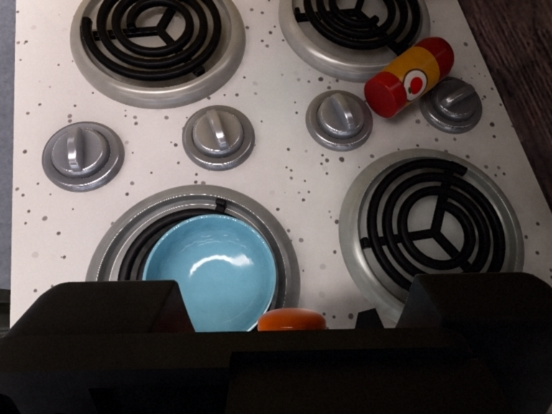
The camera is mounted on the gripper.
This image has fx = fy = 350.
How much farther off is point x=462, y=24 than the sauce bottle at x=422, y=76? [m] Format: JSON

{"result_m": 0.063}

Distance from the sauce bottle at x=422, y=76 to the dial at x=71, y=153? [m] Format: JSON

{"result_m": 0.256}

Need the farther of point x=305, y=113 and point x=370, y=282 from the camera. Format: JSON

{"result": "point x=305, y=113"}

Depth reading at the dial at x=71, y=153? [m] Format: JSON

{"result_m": 0.236}

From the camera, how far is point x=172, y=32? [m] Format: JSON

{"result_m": 0.291}

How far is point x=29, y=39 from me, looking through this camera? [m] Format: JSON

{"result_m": 0.286}

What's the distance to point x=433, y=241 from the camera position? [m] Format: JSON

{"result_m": 0.249}

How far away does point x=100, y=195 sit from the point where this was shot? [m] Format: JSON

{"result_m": 0.250}

